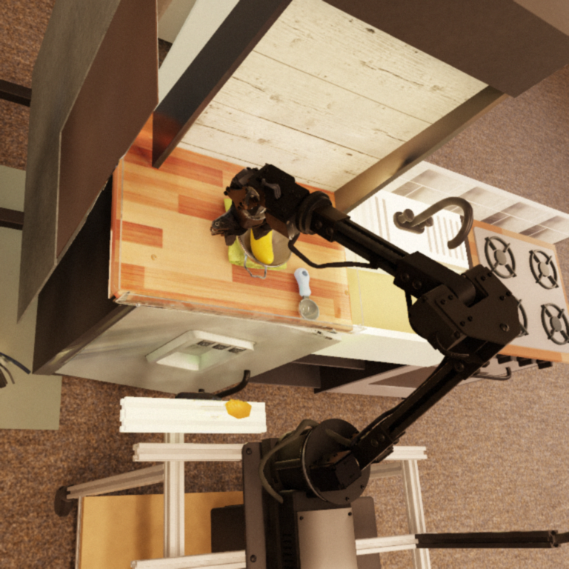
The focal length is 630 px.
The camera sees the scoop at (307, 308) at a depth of 94 cm.
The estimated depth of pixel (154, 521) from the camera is 107 cm.
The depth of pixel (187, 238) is 87 cm.
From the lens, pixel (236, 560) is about 77 cm away.
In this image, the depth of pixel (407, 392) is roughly 163 cm.
